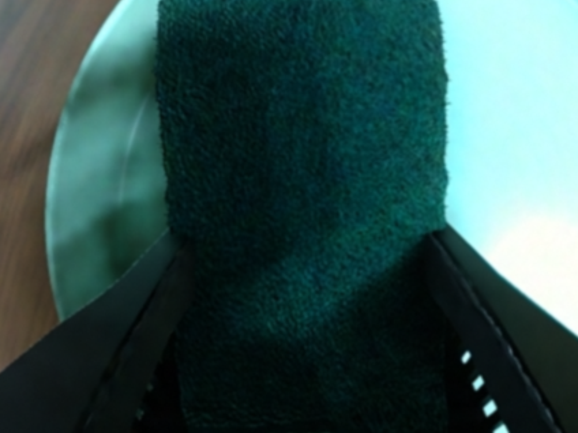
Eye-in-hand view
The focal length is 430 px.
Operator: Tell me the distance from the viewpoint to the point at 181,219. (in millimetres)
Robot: It's roughly 74 mm from the lens.
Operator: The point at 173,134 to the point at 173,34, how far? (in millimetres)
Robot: It comes to 19 mm.
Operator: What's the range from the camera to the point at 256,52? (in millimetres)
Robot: It's 72 mm away.
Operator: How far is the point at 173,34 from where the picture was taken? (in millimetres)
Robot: It's roughly 72 mm from the lens.
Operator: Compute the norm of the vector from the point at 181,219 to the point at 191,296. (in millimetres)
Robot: approx 14 mm
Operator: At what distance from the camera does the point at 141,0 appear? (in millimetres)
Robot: 92 mm or so.
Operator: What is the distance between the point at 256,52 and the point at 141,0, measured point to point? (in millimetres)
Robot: My estimate is 44 mm.
